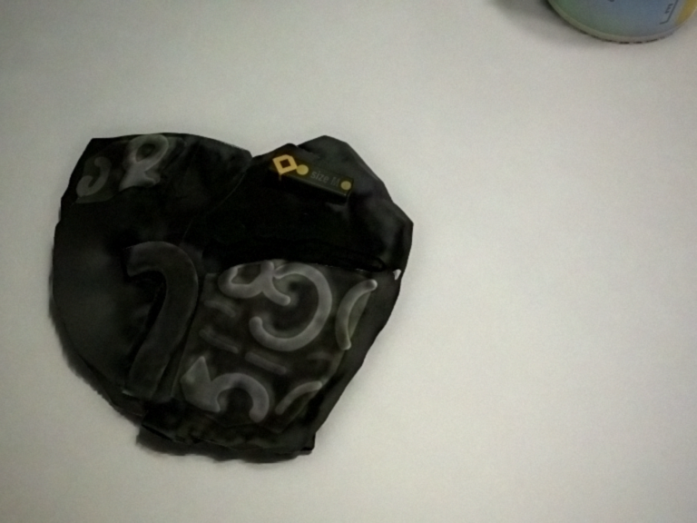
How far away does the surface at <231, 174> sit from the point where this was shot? About 19.8 in
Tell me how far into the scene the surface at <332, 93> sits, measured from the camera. About 21.7 in
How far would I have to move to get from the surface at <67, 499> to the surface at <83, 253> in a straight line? About 5.1 in
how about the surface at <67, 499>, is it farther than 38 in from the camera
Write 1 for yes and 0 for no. 0
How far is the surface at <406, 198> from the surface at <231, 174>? About 4.1 in
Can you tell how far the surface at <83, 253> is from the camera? About 18.8 in
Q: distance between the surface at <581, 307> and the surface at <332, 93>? About 8.0 in
